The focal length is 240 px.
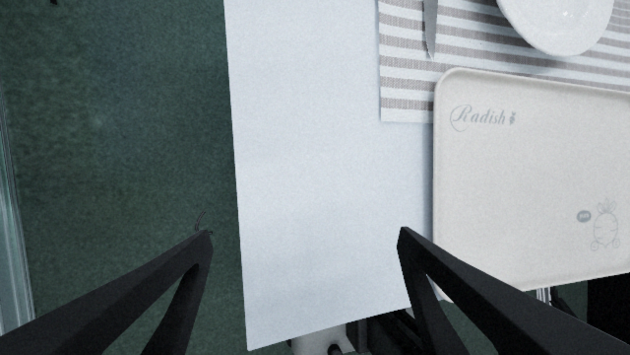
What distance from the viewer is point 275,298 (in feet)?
0.759

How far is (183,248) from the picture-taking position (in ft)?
0.303

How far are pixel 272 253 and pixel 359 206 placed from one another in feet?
0.331

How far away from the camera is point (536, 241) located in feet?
1.060

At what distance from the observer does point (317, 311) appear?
0.244 metres

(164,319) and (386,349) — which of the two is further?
(386,349)

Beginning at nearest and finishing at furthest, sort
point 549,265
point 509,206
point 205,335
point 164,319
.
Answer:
point 164,319 < point 509,206 < point 549,265 < point 205,335

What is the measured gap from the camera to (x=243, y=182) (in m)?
0.225

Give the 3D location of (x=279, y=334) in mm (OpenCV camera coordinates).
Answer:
(-34, 149, 232)

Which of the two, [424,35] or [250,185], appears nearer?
[250,185]

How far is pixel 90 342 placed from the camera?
0.181 feet

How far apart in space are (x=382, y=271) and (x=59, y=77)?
39.75 inches

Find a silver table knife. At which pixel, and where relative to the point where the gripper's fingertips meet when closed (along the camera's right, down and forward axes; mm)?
(429, 15), offset (133, -209, 157)

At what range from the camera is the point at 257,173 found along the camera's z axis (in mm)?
229

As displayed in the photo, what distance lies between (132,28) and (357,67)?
86.5cm

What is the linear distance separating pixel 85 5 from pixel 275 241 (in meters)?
0.995

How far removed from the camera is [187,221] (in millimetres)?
804

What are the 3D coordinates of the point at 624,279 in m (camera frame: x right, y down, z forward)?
(1.527, 0.503, 1.208)
